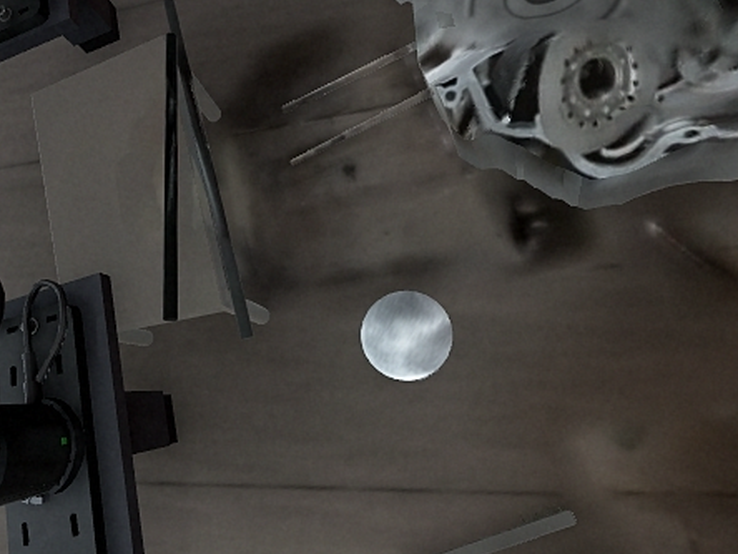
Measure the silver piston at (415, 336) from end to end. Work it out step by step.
Real size ≈ 6.3 cm
Endpoints: (361, 336), (451, 336)
Apparent size = 451 − 361 = 90 px
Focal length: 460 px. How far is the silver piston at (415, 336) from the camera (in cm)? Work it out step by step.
Depth = focal length × real size ÷ apparent size = 460 × 6.3 ÷ 90 = 32.2 cm
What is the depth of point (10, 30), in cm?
40.3
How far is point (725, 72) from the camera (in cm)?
30.3
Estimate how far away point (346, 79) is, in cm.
42.0
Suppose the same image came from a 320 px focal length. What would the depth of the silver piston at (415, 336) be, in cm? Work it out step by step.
Depth = focal length × real size ÷ apparent size = 320 × 6.3 ÷ 90 = 22.4 cm
